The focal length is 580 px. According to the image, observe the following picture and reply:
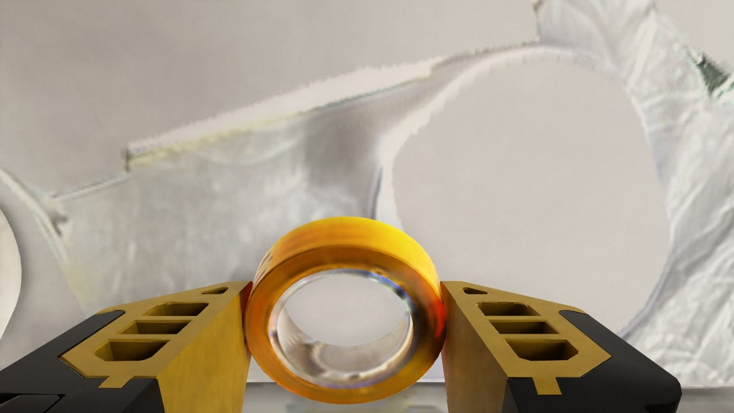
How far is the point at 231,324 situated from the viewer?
0.421 ft

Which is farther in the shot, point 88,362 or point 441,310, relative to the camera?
point 441,310

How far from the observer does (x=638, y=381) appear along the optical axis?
0.087m

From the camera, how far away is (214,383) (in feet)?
0.383

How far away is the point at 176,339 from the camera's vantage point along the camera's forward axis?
4.07 inches

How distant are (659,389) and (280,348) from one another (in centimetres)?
8.5

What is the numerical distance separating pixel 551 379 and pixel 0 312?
14.1 cm

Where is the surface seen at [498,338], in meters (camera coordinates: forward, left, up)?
(0.104, -0.023, -0.023)

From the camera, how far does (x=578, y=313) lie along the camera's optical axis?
0.389ft

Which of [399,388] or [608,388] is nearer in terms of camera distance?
[608,388]

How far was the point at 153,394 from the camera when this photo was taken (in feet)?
0.283

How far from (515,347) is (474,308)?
0.060ft

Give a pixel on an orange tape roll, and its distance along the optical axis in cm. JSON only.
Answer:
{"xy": [300, 376], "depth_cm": 14.5}

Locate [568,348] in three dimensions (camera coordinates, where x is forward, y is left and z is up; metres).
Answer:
(0.102, -0.035, -0.025)

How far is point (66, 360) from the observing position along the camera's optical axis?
0.309ft

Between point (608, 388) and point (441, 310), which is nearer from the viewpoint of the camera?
point (608, 388)

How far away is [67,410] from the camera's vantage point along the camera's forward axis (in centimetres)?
7.7
